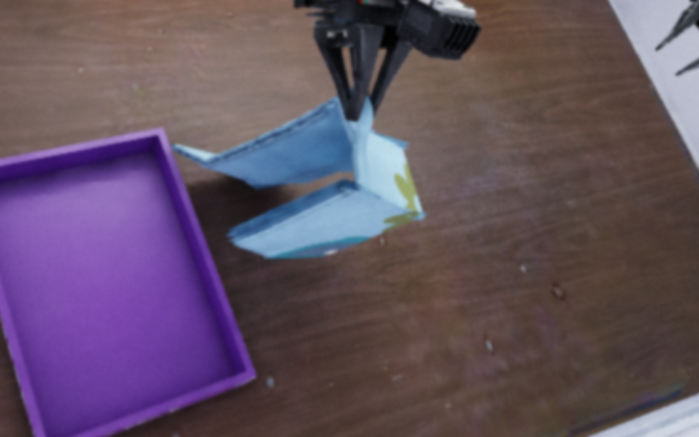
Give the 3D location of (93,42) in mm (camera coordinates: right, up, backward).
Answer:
(-304, 209, -816)

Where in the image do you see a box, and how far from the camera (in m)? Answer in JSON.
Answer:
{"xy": [147, 302], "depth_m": 0.720}

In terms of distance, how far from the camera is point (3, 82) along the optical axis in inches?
29.68

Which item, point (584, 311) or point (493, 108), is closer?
point (584, 311)

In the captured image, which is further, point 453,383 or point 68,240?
point 453,383

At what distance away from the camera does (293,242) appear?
66.4 centimetres

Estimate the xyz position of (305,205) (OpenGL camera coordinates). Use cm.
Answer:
(-3.8, 1.1, -60.3)

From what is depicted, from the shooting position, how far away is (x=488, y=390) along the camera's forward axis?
0.846 m

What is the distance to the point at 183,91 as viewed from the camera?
839 millimetres

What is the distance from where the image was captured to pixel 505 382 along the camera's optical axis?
33.83 inches

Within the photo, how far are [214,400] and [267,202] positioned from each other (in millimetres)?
237

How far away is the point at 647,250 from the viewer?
1038 mm

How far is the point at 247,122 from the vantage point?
0.857 metres

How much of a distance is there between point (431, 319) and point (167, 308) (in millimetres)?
316

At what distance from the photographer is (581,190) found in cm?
103.3

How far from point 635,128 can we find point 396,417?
635mm

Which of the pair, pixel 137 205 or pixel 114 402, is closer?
pixel 114 402

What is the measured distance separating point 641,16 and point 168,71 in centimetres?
86.2
